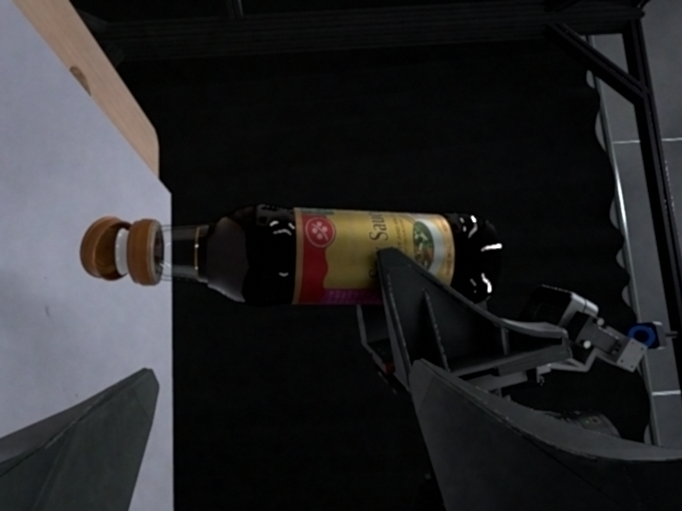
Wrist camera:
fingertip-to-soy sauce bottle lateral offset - 0.9cm right
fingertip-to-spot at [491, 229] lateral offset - 12.9cm right
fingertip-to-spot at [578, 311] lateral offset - 20.0cm right
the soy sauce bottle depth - 25.0cm
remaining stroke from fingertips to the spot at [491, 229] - 12.8cm
